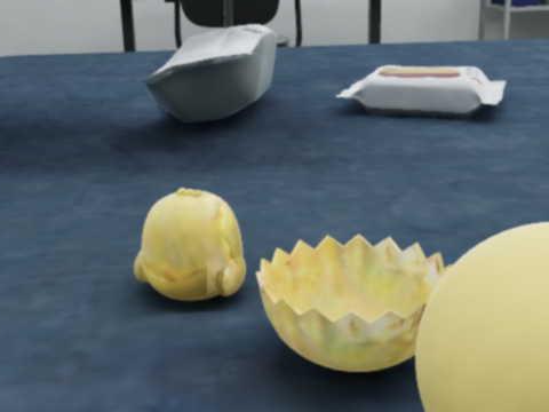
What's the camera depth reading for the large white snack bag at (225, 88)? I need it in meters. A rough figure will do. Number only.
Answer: 0.43
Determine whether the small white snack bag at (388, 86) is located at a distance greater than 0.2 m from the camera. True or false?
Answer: True
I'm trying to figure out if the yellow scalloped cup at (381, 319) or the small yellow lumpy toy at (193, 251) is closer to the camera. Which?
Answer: yellow scalloped cup
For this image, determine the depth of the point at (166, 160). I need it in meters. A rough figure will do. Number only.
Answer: 0.39
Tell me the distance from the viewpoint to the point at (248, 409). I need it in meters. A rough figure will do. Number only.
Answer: 0.17
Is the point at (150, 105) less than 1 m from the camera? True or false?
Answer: True
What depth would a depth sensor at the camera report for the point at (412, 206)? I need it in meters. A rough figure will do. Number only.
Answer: 0.31
